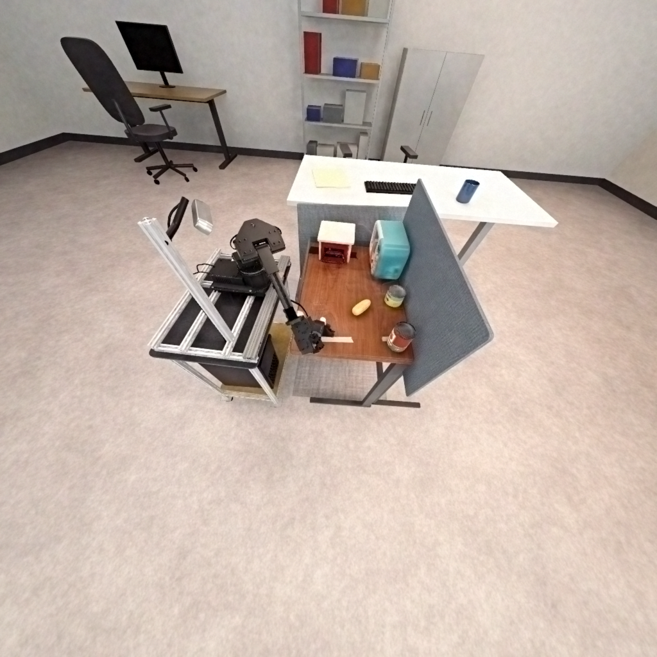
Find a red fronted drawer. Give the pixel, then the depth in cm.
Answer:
(339, 255), 83.5 cm

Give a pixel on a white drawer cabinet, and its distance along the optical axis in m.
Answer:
(326,234), 0.811 m

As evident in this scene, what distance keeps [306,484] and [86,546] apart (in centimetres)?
91.6

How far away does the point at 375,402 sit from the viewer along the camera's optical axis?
1.159m

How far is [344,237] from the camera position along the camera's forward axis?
80.5 centimetres

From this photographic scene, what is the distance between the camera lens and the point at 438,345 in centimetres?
50.3

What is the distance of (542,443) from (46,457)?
8.574 feet

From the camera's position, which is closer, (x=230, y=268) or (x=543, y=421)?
(x=230, y=268)

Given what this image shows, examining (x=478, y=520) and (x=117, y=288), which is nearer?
(x=478, y=520)

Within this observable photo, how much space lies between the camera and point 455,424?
1.148 metres

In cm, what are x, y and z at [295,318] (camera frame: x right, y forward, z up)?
(-7.9, 46.9, 2.4)

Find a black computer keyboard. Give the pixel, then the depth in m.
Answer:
[394, 187], 1.201 m

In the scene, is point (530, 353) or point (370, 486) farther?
point (530, 353)

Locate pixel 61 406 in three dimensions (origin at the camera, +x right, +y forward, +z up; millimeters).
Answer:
(-1496, 1098, -436)

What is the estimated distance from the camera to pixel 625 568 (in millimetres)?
855

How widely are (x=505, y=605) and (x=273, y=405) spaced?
125.5 centimetres

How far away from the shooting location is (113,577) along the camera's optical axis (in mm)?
771

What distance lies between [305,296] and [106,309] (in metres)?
1.741

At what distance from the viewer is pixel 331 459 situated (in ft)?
3.358

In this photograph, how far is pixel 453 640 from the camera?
0.729 meters
